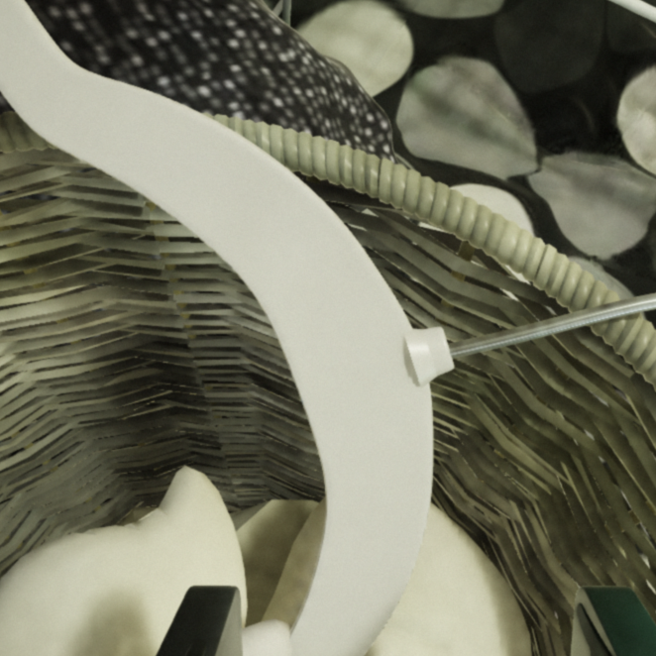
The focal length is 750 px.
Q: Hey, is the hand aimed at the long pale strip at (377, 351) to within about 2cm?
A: No
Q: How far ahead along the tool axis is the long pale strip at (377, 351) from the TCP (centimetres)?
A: About 3.4cm
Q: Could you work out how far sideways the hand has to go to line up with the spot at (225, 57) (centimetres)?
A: 7.5cm to the left
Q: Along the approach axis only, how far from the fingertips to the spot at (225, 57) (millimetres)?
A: About 291mm
